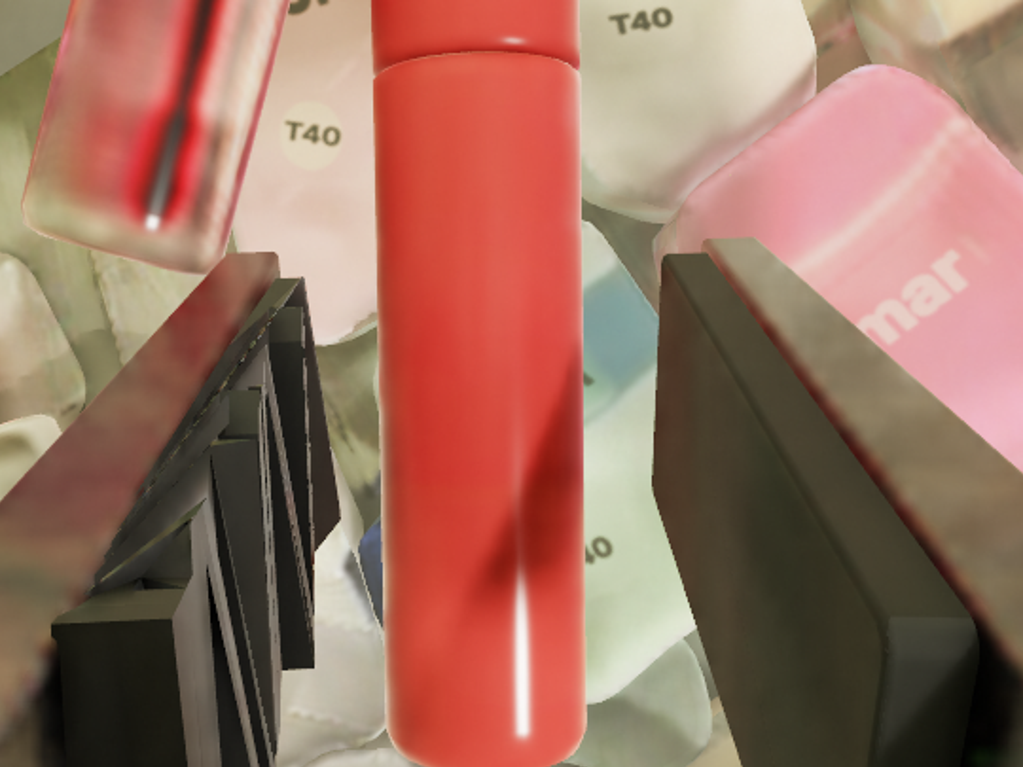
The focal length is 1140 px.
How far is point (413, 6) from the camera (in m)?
0.086
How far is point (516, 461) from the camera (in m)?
0.087
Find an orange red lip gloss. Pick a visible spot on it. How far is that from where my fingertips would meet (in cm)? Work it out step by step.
Where the fingertips would meet: at (490, 379), depth: about 8.5 cm
Orange red lip gloss: at (520, 345), depth: about 8.7 cm
Forward = object depth - fingertip depth = 8.7 - 8.5 = 0.2 cm
Right of the fingertips: about 0.2 cm
Down from the fingertips: about -0.3 cm
Distance = sqrt(forward^2 + right^2 + down^2) = sqrt(0.2^2 + 0.2^2 + (-0.3)^2) = 0.4 cm
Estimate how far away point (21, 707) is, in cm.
3.5
